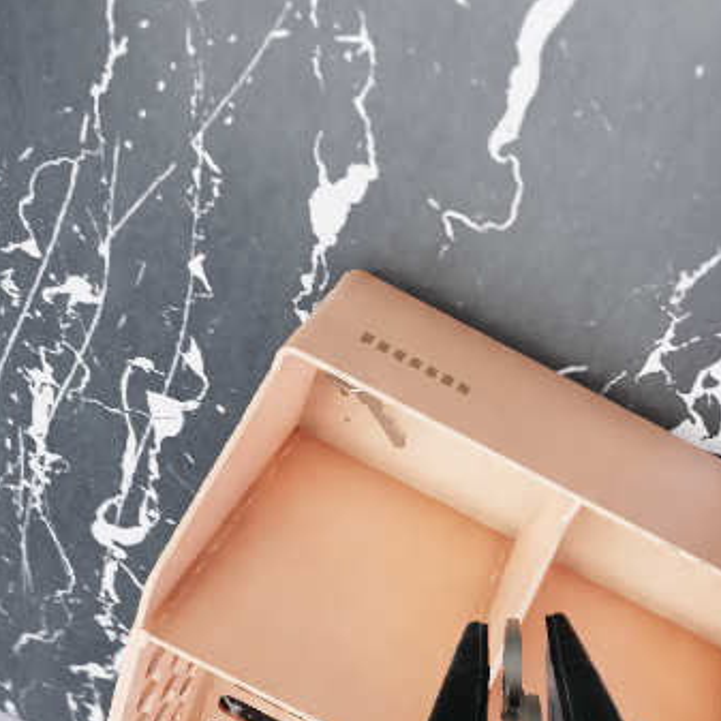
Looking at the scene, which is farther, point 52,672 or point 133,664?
point 52,672

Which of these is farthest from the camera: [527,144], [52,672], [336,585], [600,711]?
[52,672]

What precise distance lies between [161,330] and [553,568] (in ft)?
0.475

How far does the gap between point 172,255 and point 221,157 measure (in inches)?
1.53

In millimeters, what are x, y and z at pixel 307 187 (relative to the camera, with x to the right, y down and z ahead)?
(-13, -46, 251)

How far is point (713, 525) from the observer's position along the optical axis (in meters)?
0.220

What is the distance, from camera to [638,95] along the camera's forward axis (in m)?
0.203

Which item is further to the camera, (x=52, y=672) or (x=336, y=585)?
(x=52, y=672)

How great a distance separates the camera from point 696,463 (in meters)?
0.237

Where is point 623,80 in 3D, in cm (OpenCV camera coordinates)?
(5.9, -6.3, 20.3)

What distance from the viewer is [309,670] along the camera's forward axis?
23.1 cm

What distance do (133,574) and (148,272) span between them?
0.480 feet

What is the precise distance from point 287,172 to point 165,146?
0.118ft

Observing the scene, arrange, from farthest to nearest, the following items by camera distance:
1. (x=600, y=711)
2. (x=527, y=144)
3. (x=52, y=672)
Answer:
(x=52, y=672), (x=527, y=144), (x=600, y=711)

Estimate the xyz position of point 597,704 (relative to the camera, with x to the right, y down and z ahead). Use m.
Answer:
(0.027, 0.039, 0.098)

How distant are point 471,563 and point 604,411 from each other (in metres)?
0.066

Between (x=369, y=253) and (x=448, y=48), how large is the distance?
0.198ft

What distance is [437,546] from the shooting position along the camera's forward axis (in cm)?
27.4

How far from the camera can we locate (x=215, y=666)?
0.740 feet

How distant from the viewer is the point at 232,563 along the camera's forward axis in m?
0.249

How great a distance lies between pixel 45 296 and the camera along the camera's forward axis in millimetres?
310

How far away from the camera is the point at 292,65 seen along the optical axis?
234 millimetres

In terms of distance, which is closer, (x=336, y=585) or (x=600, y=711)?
(x=600, y=711)
